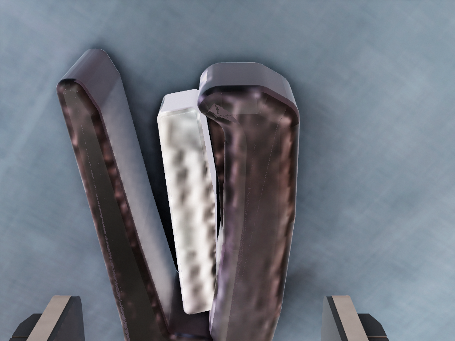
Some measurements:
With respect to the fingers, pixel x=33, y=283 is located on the left.
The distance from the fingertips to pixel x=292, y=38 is 8 centimeters.
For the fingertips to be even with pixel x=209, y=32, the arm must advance 1 centimeter.
